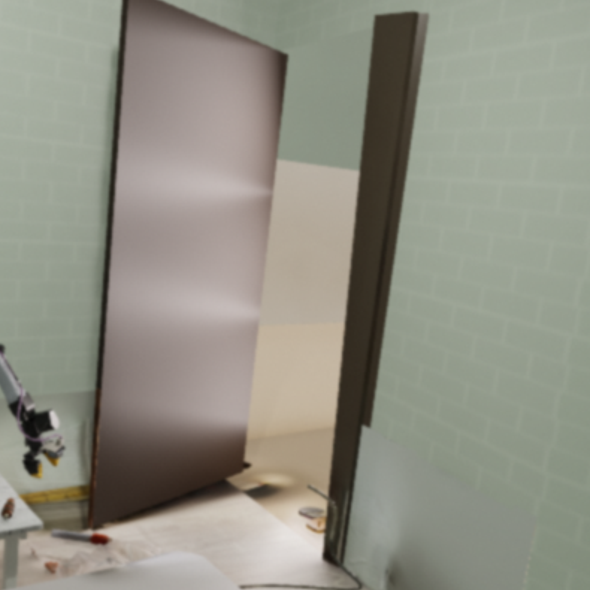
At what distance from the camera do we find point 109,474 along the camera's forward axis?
289.8cm

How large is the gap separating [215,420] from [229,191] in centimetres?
103.7

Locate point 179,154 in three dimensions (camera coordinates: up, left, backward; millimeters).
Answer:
(544, 448, -2950)

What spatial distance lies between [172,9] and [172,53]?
14.8 cm

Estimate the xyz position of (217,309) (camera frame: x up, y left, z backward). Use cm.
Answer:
(-6.6, 34.2, -331.4)

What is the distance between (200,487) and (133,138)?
1.619 metres

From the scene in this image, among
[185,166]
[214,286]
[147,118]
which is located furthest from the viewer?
[214,286]

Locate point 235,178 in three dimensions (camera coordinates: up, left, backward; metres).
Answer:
(0.499, 0.258, -3.269)

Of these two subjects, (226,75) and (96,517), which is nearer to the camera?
(96,517)

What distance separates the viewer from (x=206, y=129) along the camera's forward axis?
3060 millimetres

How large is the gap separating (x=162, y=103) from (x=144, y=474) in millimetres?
1478

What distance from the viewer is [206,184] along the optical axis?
311.6 centimetres

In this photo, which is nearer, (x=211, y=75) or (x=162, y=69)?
(x=162, y=69)

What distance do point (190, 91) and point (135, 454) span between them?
1.451 metres

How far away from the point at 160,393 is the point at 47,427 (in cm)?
60.1

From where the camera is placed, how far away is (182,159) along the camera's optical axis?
2.968 metres

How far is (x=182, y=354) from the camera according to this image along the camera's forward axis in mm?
3163

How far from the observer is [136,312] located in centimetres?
288.4

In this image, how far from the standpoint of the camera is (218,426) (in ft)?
11.382

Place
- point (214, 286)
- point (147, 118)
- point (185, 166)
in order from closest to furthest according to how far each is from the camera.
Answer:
point (147, 118) → point (185, 166) → point (214, 286)

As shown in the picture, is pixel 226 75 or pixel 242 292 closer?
pixel 226 75

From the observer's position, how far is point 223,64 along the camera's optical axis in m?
3.082

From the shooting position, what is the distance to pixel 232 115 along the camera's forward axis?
3183mm
